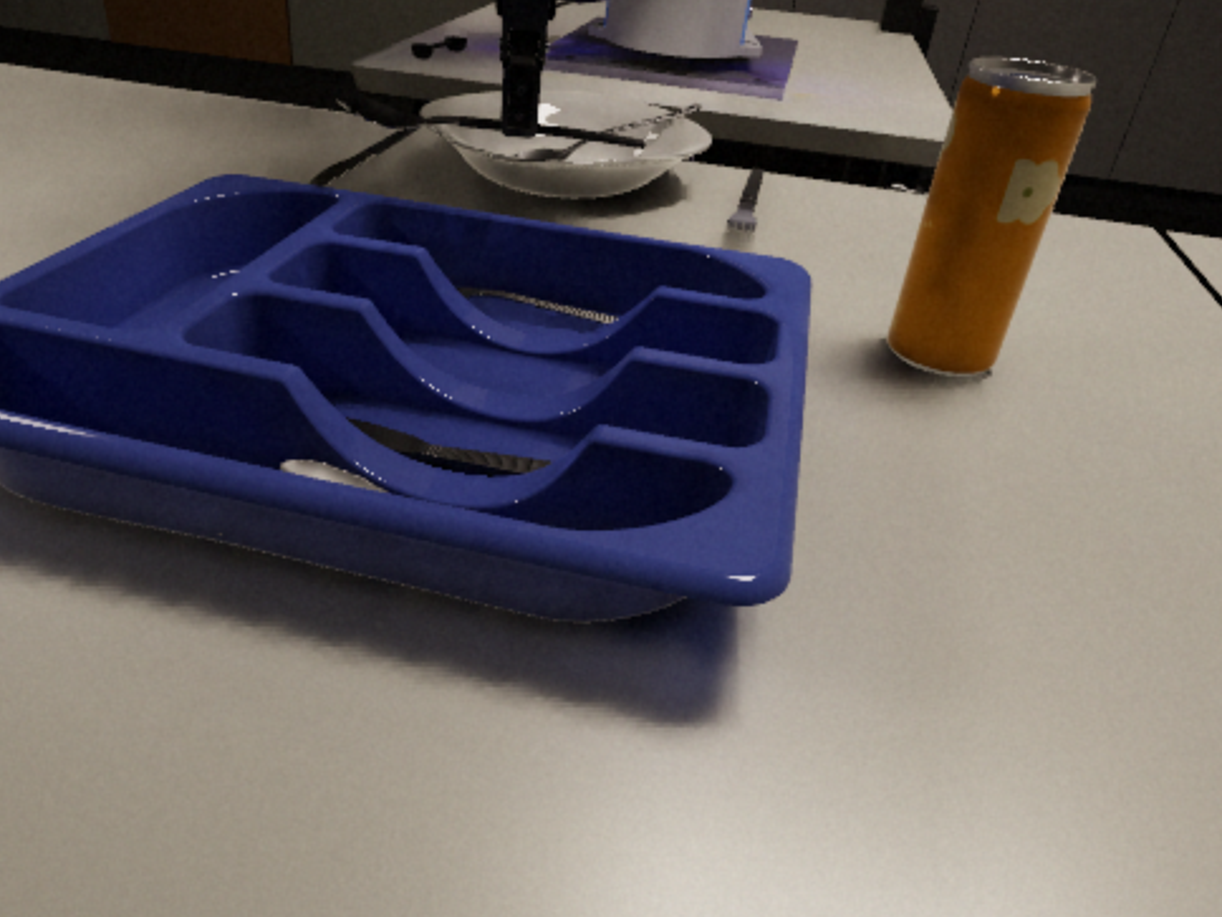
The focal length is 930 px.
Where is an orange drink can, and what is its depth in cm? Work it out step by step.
Location: (930, 327)
Edges: (934, 371), (1037, 60)
Size in pixels = sqrt((1037 - 934)^2 + (371 - 60)^2) = 328 px
Actual size: about 15.6 cm
Depth = focal length * actual size / size in pixels = 930 * 15.6 / 328 = 44.2 cm
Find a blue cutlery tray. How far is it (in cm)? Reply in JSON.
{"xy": [657, 476], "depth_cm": 33.0}
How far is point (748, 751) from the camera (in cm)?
27.5
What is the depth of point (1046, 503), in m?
0.40
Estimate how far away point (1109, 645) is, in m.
0.33
